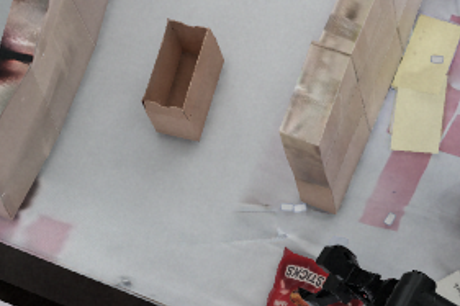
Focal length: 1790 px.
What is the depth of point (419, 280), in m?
3.68
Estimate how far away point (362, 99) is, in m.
4.01
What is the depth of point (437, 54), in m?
4.23
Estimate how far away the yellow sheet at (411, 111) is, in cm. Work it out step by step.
True span ≈ 11.1 cm
Endpoints: (394, 110), (441, 115)
Apparent span = √((441 − 394)² + (115 − 110)²) = 47 px
Depth = focal length × true span / apparent span = 1790 × 11.1 / 47 = 422.7 cm
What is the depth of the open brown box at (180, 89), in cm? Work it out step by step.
True span ≈ 26.6 cm
Endpoints: (166, 134), (200, 26)
Apparent span = √((200 − 166)² + (134 − 26)²) = 113 px
Depth = focal length × true span / apparent span = 1790 × 26.6 / 113 = 421.4 cm
